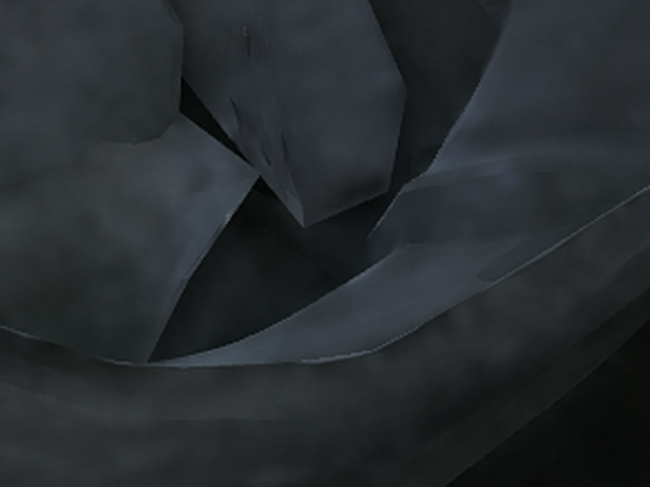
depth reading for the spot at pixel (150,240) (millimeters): 678
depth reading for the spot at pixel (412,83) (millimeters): 711
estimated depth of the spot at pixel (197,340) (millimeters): 696
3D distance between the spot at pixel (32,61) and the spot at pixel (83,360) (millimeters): 159
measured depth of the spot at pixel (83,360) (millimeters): 536
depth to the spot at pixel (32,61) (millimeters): 684
